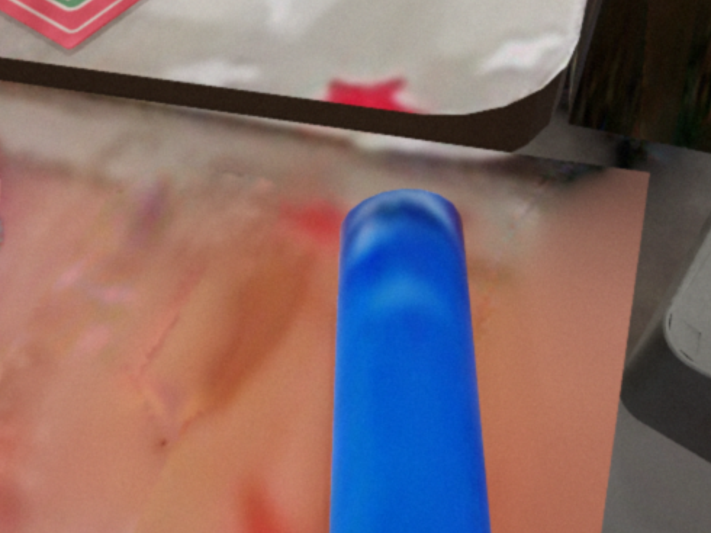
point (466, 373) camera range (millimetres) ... 115
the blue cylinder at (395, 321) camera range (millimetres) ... 116
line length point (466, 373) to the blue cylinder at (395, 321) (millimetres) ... 16
